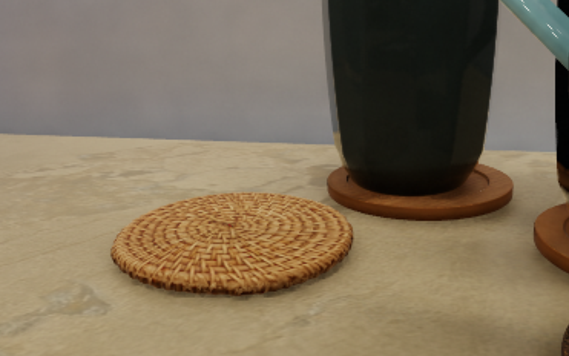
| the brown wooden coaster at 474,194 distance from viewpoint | 27.0 cm |
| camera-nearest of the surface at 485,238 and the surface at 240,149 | the surface at 485,238 |
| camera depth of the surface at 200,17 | 45.8 cm |
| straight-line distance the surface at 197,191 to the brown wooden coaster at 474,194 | 14.5 cm |
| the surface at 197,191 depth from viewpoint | 31.7 cm |
